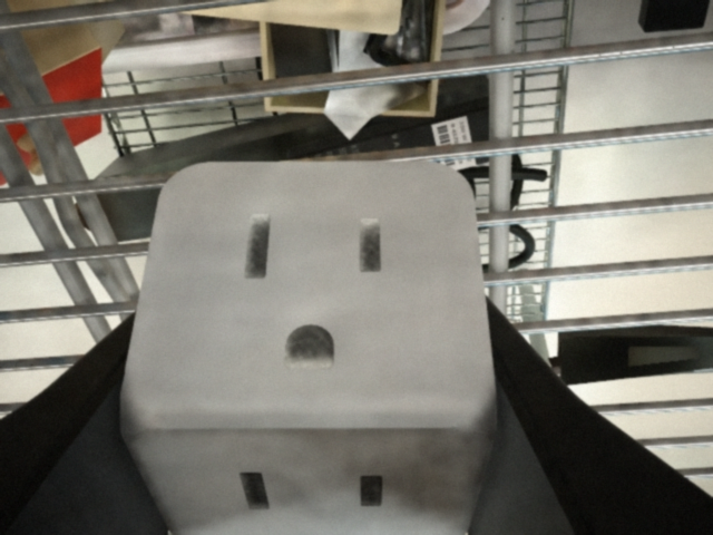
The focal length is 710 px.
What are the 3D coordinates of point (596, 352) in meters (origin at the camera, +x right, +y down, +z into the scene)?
(0.070, 0.025, 0.205)

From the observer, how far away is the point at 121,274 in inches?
8.57

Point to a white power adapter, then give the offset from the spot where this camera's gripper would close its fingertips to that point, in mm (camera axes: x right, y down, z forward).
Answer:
[269,343], offset (-6, 0, -22)

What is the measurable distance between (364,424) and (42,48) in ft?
1.022

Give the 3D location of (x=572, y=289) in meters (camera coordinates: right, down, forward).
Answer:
(0.350, 0.035, 1.147)

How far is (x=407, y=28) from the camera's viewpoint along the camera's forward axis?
1.698 ft

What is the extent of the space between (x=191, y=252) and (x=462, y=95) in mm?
669

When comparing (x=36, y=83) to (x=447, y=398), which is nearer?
(x=447, y=398)

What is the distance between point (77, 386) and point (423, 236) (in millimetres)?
40

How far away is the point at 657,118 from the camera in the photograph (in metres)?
0.935

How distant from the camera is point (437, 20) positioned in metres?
0.500

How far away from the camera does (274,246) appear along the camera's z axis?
0.080 metres

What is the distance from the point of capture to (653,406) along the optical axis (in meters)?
0.217

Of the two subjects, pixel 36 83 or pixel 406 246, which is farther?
pixel 36 83

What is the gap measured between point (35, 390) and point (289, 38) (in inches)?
42.95

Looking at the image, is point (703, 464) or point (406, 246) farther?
point (703, 464)

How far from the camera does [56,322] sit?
1.223 m

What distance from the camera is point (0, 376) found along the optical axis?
4.347 ft
